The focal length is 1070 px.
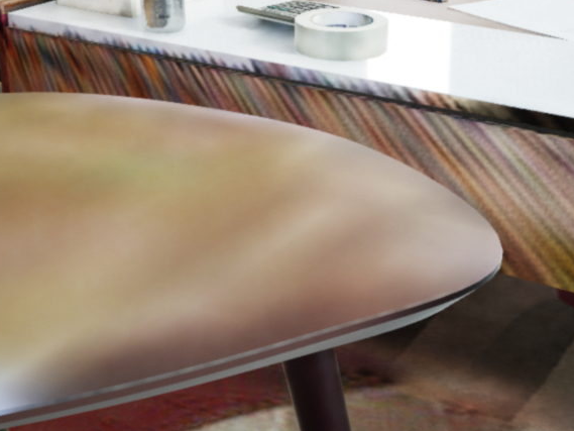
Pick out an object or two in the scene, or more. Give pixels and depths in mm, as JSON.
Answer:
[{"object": "white tape roll", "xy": [331, 28], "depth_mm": 1280}, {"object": "paper sheet", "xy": [570, 19], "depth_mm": 1491}, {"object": "white board", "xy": [464, 70], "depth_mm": 1252}]

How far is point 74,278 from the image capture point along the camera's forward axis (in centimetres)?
56.1

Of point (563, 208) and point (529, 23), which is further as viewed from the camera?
point (529, 23)

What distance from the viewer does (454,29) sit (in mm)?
1421

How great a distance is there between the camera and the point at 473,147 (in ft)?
3.830

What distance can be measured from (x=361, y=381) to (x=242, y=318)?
34.84 inches

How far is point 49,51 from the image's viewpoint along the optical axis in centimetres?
146.0

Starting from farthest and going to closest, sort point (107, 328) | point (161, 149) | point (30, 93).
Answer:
point (30, 93) → point (161, 149) → point (107, 328)

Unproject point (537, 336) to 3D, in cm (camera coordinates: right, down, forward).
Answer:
(35.0, 17.0, 148.2)

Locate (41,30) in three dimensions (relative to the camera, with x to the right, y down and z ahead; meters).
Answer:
(-0.328, -0.248, 1.464)

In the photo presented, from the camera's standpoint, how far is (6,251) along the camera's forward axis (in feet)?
1.929

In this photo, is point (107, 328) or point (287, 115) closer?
point (107, 328)

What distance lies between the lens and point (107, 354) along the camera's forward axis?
19.44 inches

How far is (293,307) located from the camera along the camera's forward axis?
53.2 cm

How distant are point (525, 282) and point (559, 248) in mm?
483

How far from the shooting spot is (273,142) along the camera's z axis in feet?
2.421

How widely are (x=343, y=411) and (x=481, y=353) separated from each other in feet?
2.794

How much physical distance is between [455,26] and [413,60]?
17.8cm
